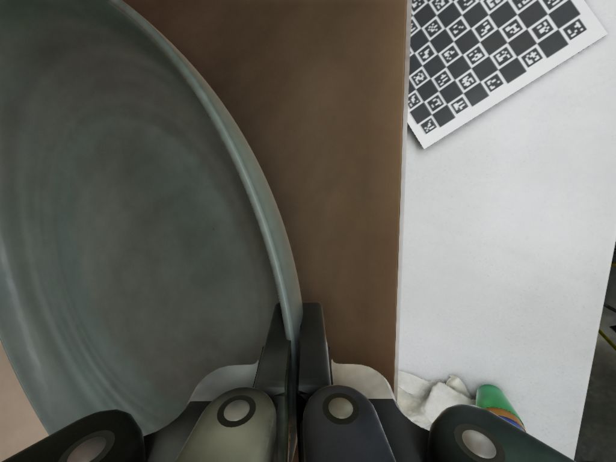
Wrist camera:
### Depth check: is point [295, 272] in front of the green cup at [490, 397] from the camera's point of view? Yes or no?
yes

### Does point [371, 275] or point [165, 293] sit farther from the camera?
point [165, 293]

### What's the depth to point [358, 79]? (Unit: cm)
8.0 cm

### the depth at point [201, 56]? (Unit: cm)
10.5 cm

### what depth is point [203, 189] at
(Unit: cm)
10.7 cm

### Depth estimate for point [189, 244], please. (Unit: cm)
11.6 cm

